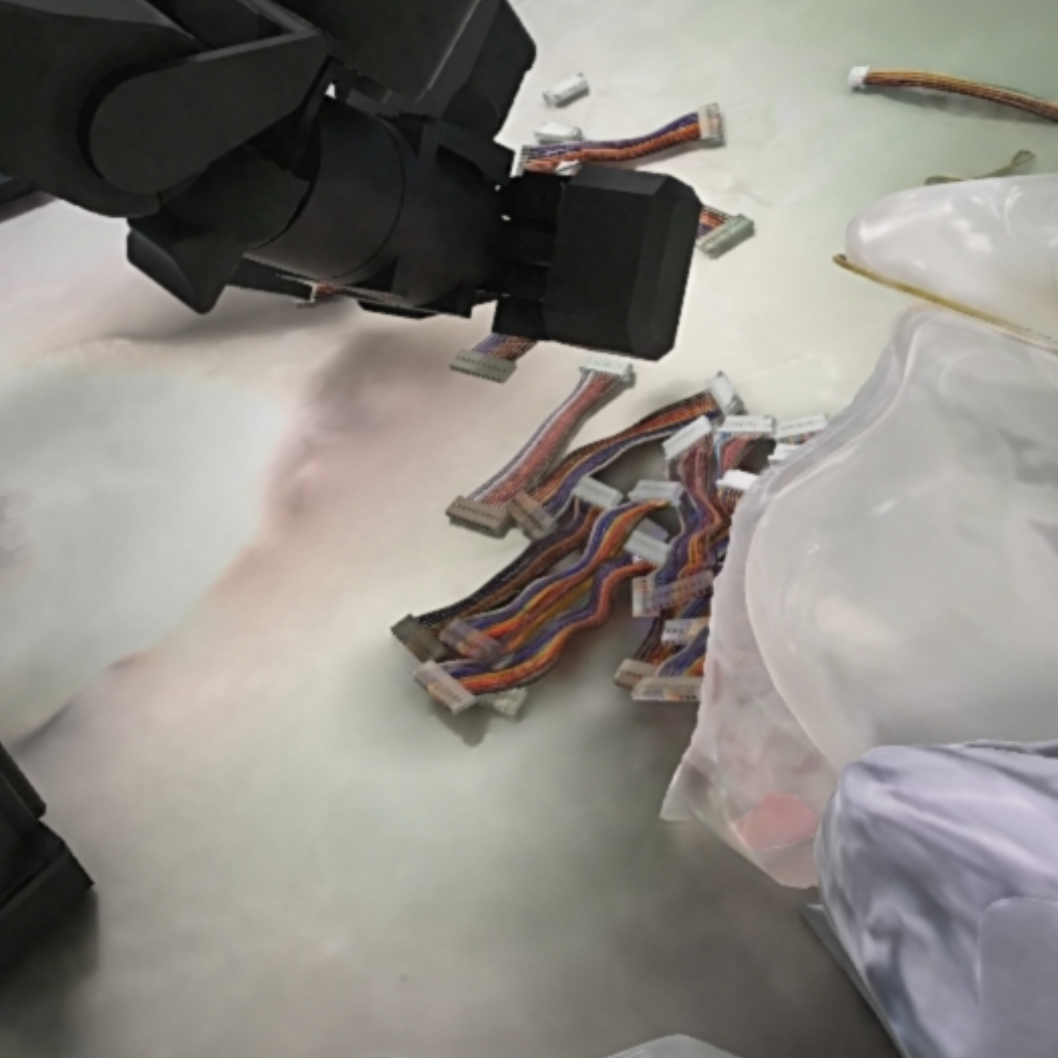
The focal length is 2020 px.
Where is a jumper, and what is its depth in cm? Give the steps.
Pixel: (657, 426)
Edge pixels: (516, 521), (730, 383)
Size in pixels = sqrt((730 - 516)^2 + (521 - 383)^2) = 255 px
Real size: about 10.4 cm
Depth = focal length * real size / size in pixels = 2020 * 10.4 / 255 = 82.4 cm
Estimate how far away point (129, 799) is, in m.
0.735
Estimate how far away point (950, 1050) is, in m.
0.559
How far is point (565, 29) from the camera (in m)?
1.035
